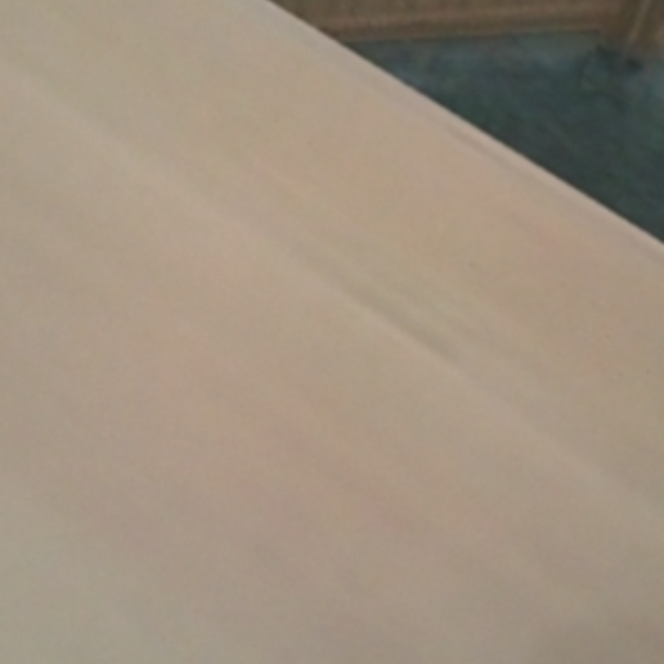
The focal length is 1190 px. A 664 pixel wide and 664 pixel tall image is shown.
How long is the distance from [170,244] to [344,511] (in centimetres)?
9.7

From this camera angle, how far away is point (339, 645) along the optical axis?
0.29 m

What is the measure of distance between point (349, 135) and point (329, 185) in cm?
2.1

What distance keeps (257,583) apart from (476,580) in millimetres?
55

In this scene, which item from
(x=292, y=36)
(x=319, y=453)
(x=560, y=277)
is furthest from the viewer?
(x=292, y=36)

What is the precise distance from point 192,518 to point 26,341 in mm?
70

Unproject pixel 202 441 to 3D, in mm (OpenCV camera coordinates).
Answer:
(-34, 29, 318)

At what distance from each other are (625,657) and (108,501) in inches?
5.37

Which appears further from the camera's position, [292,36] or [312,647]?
[292,36]

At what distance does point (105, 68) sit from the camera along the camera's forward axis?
384mm

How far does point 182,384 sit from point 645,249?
14.6cm

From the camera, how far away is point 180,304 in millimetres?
340

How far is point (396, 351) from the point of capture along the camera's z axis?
0.34 meters

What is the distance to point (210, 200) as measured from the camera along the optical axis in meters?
0.36

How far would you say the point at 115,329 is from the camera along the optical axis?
335 millimetres

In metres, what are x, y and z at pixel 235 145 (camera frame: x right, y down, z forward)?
(-0.030, -0.058, 0.371)

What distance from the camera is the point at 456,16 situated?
51.98 inches

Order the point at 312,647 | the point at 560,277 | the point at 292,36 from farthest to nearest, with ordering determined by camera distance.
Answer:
1. the point at 292,36
2. the point at 560,277
3. the point at 312,647

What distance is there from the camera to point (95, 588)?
296 mm

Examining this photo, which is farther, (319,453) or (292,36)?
(292,36)

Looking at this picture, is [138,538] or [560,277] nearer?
[138,538]

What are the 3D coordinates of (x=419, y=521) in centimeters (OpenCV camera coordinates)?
(2.3, 4.9, 31.0)

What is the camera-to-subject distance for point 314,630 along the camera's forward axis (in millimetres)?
294
